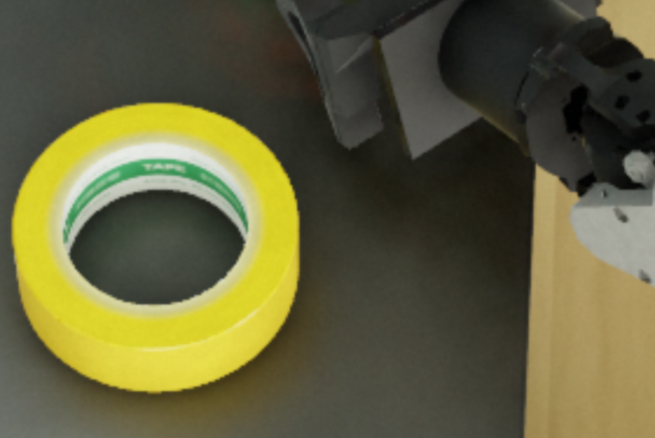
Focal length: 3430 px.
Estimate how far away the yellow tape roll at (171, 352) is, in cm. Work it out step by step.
Real size ≈ 12.3 cm
Opposite edges: (155, 103), (155, 391)
Size in pixels = 391 − 103 = 288 px
Distance = focal length × real size / size in pixels = 3430 × 12.3 / 288 = 146.5 cm
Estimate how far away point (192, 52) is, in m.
1.499
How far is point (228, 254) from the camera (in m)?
1.446
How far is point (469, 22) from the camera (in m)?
1.400
